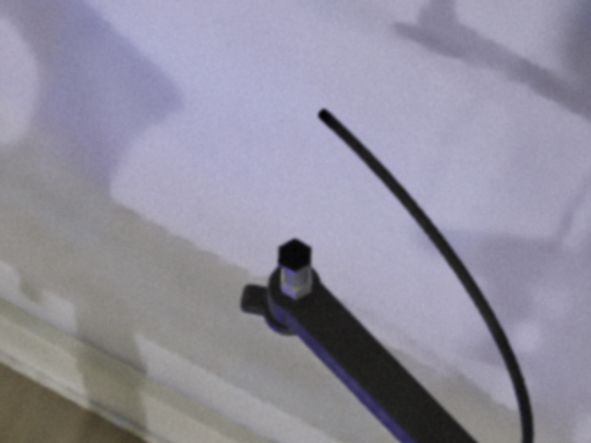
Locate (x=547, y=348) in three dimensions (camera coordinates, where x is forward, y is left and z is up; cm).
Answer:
(119.6, -15.8, -8.0)

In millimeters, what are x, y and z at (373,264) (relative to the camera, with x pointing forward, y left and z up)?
(1223, -50, -28)

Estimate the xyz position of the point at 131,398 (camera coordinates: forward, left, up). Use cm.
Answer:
(184.2, 15.9, -17.1)

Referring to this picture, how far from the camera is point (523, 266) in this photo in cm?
109.9

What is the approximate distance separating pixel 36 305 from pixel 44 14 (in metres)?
0.693

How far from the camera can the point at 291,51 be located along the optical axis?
1004mm

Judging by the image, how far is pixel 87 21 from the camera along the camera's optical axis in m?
1.111

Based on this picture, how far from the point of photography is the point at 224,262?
1381 millimetres

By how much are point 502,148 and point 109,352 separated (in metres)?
0.893

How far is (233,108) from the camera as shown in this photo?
1113 millimetres

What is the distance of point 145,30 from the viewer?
3.539ft

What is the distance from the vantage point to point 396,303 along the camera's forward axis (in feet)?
4.154

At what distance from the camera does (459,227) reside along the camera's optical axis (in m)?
1.096

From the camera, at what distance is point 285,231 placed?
1.253 m
